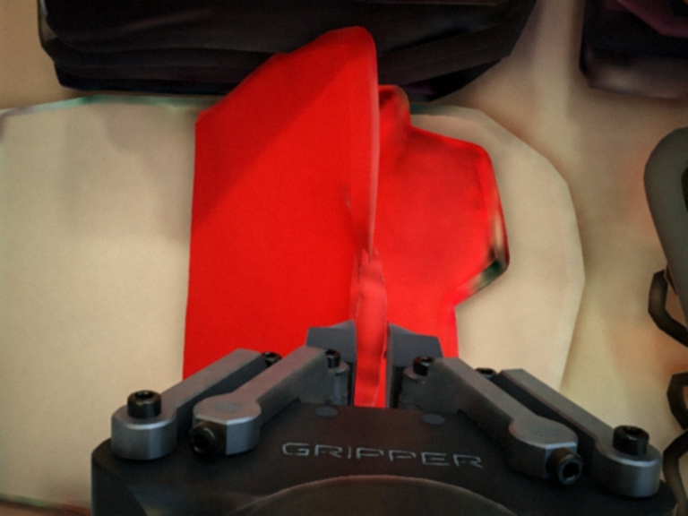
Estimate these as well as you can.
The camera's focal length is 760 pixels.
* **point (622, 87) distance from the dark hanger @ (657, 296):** 3 inches
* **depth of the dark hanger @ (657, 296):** 11 inches
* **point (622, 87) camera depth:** 12 inches
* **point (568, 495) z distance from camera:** 5 inches
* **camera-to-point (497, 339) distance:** 12 inches
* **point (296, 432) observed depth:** 5 inches
